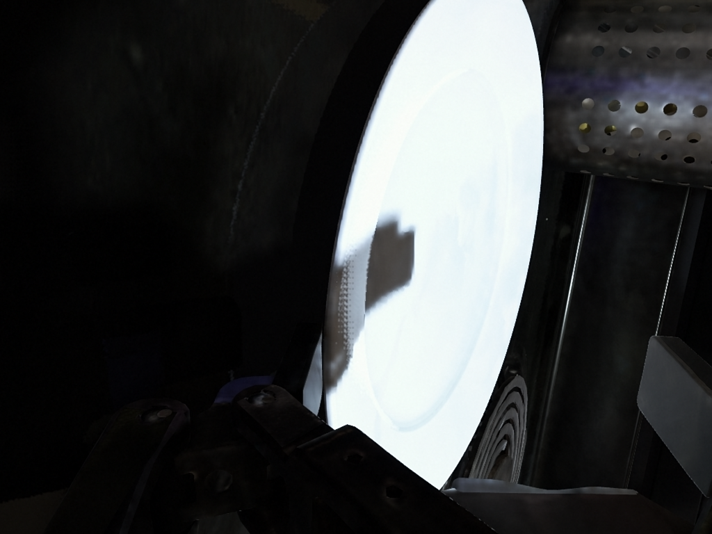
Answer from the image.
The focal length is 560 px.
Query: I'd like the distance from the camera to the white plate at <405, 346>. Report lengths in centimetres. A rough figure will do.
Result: I'd say 23 cm.
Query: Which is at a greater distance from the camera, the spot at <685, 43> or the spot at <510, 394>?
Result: Looks like the spot at <510, 394>.
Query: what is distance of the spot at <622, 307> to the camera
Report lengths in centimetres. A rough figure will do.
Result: It's 54 cm away.
